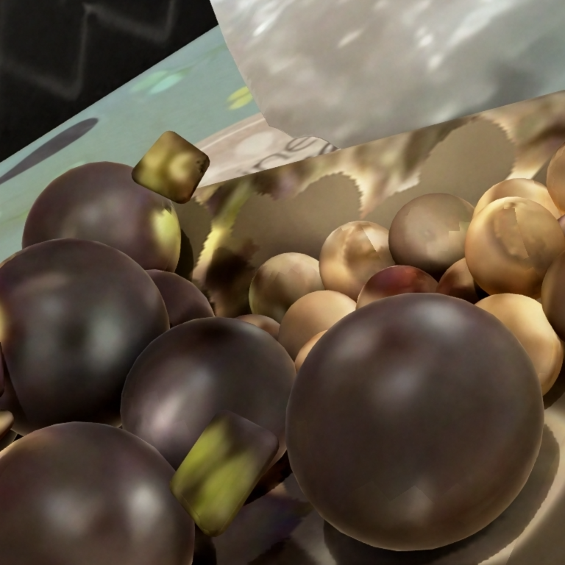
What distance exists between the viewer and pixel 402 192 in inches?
16.31

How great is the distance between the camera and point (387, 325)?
0.286 m

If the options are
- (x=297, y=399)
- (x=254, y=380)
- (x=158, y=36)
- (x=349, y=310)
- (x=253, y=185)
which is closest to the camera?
(x=297, y=399)

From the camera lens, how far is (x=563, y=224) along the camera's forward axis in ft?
1.122

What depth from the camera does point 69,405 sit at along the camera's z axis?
0.356 meters

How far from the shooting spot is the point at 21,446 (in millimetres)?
317

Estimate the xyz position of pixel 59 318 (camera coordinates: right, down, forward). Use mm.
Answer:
(-59, 10, 352)

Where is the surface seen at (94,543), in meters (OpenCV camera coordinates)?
(-0.043, 0.059, 0.298)

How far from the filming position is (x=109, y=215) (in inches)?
16.62

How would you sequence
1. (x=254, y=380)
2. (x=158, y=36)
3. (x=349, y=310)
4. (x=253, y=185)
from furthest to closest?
(x=158, y=36) > (x=253, y=185) > (x=349, y=310) > (x=254, y=380)

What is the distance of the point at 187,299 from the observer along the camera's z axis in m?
0.409

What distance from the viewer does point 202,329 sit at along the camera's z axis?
1.147ft

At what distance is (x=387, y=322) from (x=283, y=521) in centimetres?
7.8

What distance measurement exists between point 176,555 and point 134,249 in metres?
0.137

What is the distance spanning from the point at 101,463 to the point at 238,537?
52mm

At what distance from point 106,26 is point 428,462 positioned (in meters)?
0.729

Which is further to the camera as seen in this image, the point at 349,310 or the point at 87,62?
the point at 87,62

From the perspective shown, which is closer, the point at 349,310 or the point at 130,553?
the point at 130,553

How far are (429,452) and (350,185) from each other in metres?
0.169

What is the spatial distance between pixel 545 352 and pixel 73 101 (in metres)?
0.697

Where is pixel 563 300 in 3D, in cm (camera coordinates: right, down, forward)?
(6.7, 0.4, 31.5)

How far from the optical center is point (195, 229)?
1.518ft
